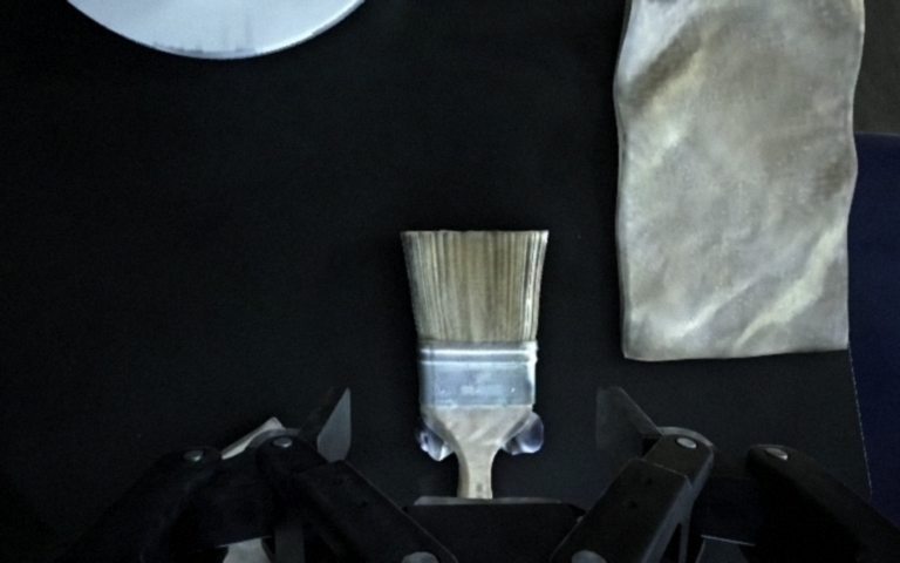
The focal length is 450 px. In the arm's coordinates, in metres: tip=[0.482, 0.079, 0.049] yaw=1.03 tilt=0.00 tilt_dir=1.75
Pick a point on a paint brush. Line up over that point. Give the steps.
Paint brush: at (496, 282)
Where the gripper would land: (467, 362)
Gap right in the picture: about 0.013 m
Gap up in the picture: about 0.038 m
Picture right, in the arm's axes = (cos(yaw), sin(yaw)) = (cos(1.03), sin(1.03)) = (0.515, 0.857)
Picture up, in the arm's axes = (-sin(yaw), cos(yaw)) = (-0.857, 0.515)
Move = gap right * picture right + gap up * picture up = 0.013 * (0.515, 0.857) + 0.038 * (-0.857, 0.515) = (-0.026, 0.031) m
New position = tip + move = (0.482, 0.079) + (-0.026, 0.031) = (0.456, 0.110) m
Length of the move = sqrt((-0.026)^2 + 0.031^2) = 0.040 m
Lined up to begin with (within 0.02 m)? 0.040 >= 0.02, so no
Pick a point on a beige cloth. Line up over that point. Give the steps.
Beige cloth: at (750, 255)
Where the gripper would land: (467, 362)
Gap right in the picture: about 0.133 m
Gap up in the picture: about 0.050 m
Picture right, in the arm's axes = (cos(yaw), sin(yaw)) = (cos(1.03), sin(1.03)) = (0.515, 0.857)
Picture up, in the arm's axes = (-sin(yaw), cos(yaw)) = (-0.857, 0.515)
Move = gap right * picture right + gap up * picture up = 0.133 * (0.515, 0.857) + 0.050 * (-0.857, 0.515) = (0.026, 0.140) m
New position = tip + move = (0.482, 0.079) + (0.026, 0.140) = (0.508, 0.219) m
Length of the move = sqrt(0.026^2 + 0.140^2) = 0.142 m
Lined up to begin with (within 0.02 m)? 0.142 >= 0.02, so no
